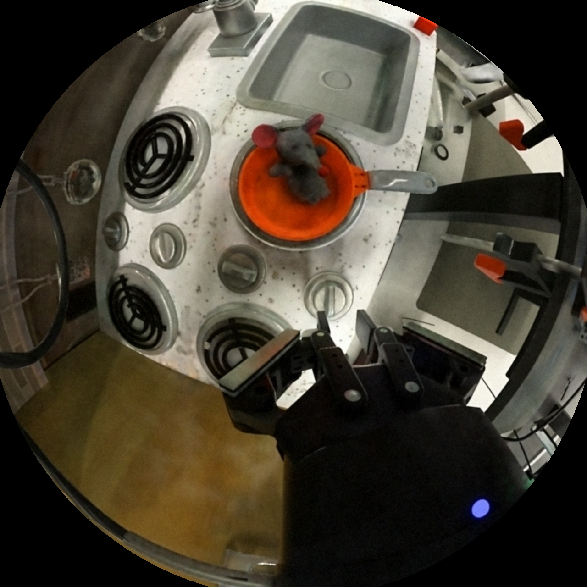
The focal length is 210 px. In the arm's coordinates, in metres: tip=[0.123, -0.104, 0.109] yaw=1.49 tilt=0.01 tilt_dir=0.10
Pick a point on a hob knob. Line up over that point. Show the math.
Hob knob: at (328, 294)
Going straight down, the gripper lands at: (334, 305)
Error right in the image ~ -0.007 m
Error up in the image ~ 0.012 m
Image right, in the arm's axes = (cos(yaw), sin(yaw)) = (cos(1.49), sin(1.49)) = (0.081, 0.997)
Image up, in the arm's axes = (-sin(yaw), cos(yaw)) = (-0.997, 0.081)
Move = error right * image right + error up * image up = -0.007 * (0.081, 0.997) + 0.012 * (-0.997, 0.081) = (-0.013, -0.006) m
Target = tip + move = (0.123, -0.104) + (-0.013, -0.006) = (0.110, -0.110) m
Distance to move = sqrt((-0.013)**2 + (-0.006)**2) = 0.014 m
Lined up before the move (within 0.02 m)? 0.014 < 0.02, so yes
